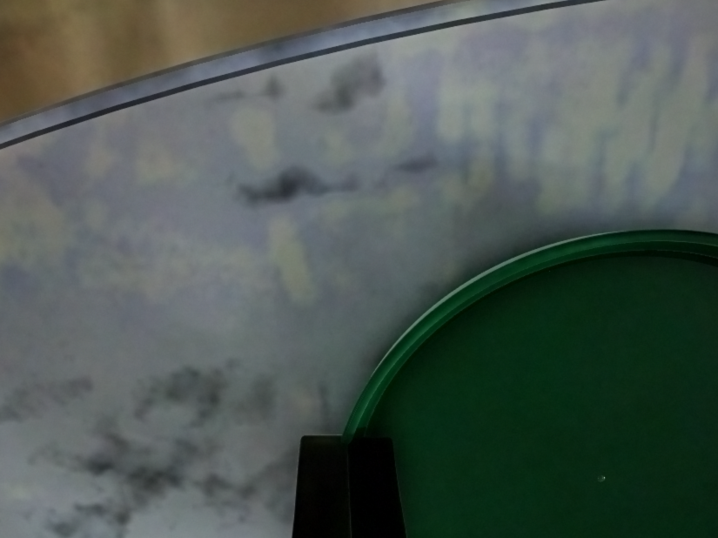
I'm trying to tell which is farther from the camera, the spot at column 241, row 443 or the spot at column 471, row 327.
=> Comparing the spot at column 471, row 327 and the spot at column 241, row 443, the more distant object is the spot at column 241, row 443.
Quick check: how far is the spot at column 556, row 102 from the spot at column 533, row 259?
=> distance from the spot at column 556, row 102 to the spot at column 533, row 259 is roughly 27 mm
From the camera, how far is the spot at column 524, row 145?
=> The spot at column 524, row 145 appears at a camera distance of 99 mm.
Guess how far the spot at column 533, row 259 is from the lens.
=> Measured from the camera, the spot at column 533, row 259 is 86 mm away.
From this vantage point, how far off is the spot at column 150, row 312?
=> From the lens, the spot at column 150, row 312 is about 106 mm away.
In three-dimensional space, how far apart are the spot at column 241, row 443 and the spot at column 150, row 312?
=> The Euclidean distance from the spot at column 241, row 443 to the spot at column 150, row 312 measures 30 mm.
